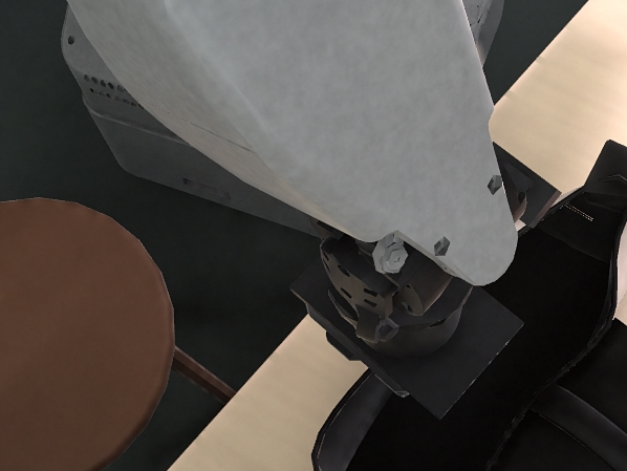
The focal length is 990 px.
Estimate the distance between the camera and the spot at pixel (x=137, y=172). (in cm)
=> 152.7 centimetres
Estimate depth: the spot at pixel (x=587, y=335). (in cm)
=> 68.4 centimetres
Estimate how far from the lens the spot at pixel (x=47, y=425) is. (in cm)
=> 99.1 centimetres
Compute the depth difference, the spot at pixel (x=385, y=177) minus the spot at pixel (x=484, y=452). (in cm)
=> -33.7 centimetres
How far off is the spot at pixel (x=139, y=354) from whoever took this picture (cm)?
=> 101.3 centimetres
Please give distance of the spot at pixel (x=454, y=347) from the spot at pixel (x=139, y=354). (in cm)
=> 57.6 centimetres
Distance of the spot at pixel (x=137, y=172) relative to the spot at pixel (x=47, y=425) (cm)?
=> 60.8 centimetres
